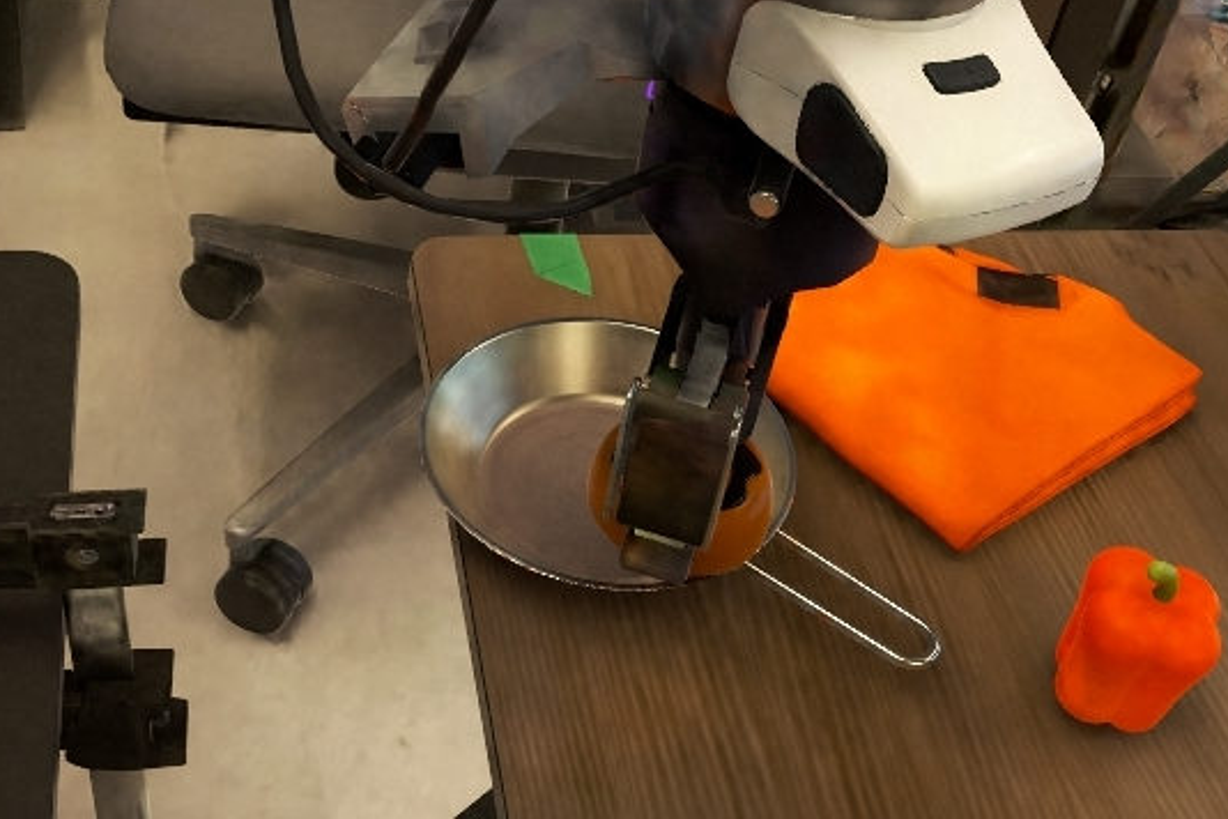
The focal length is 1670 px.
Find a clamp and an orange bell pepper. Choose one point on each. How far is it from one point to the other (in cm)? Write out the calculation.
Clamp: pixel (93, 557), depth ≈ 50.0 cm
Orange bell pepper: pixel (1139, 666), depth ≈ 53.8 cm
Gap across the image ≈ 32.6 cm
Depth gap = 53.8 - 50.0 = 3.8 cm
Total distance = √(gap across the image² + depth gap²) = √(32.6² + 3.8²) = 32.8 cm
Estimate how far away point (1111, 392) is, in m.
0.685
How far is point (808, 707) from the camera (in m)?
0.556
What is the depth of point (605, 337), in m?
0.651
